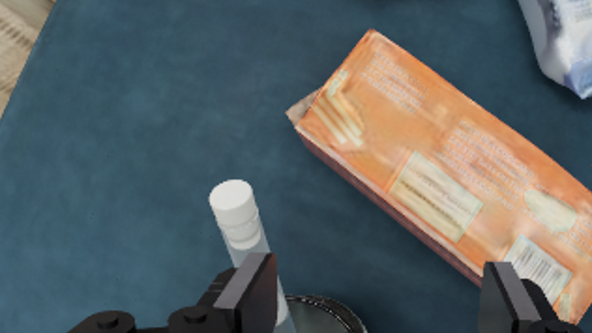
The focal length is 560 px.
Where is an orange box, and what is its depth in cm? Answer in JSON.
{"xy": [403, 133], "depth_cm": 34.8}
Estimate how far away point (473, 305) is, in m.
0.378
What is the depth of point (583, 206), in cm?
33.7
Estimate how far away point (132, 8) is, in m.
0.428
